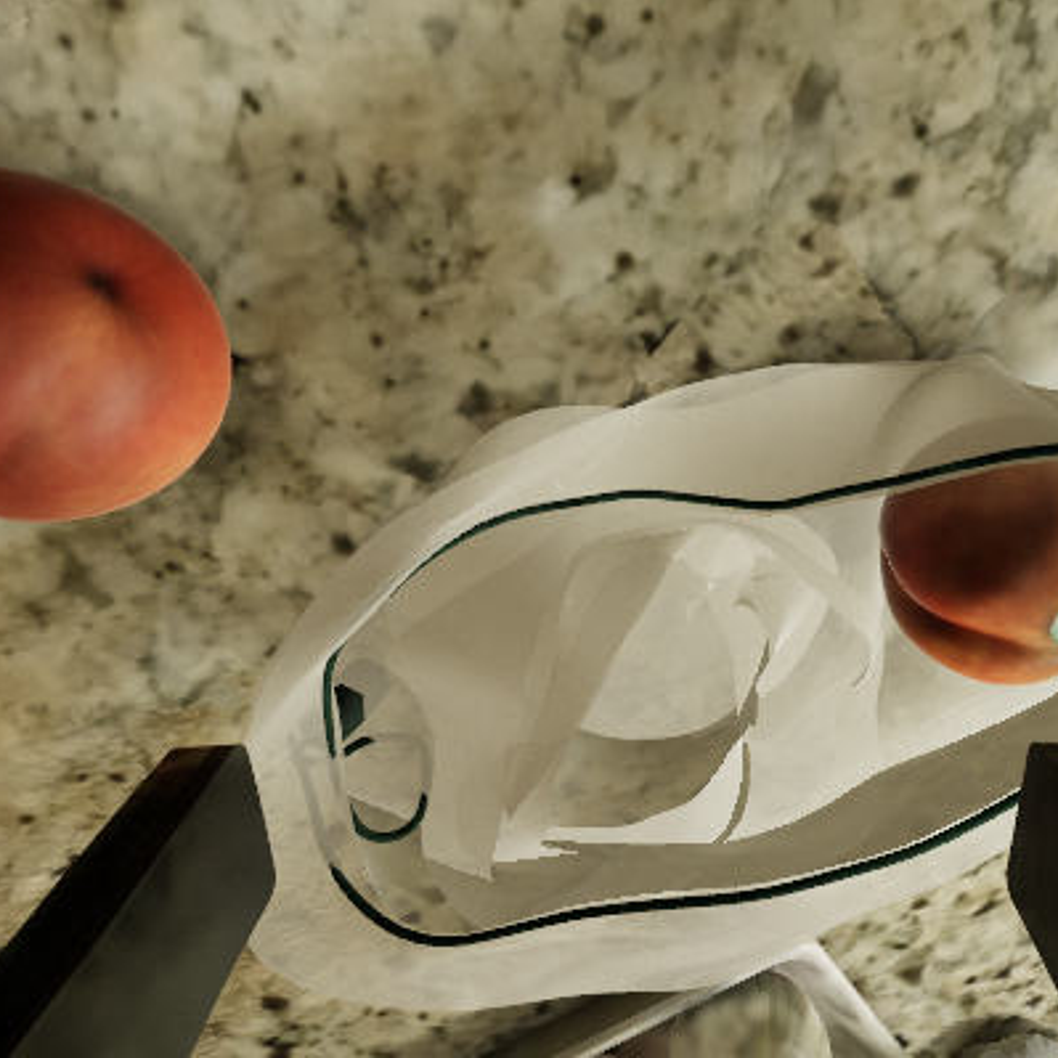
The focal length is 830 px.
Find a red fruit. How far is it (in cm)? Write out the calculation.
Location: (123, 364)
Opposite edges: (13, 170), (13, 519)
Apparent span = 519 - 170 = 349 px
True span ≈ 5.8 cm
Depth = focal length · true span / apparent span = 830 · 5.8 / 349 = 13.8 cm
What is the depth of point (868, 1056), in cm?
41.2
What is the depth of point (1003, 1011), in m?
0.445
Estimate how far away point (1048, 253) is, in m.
0.219
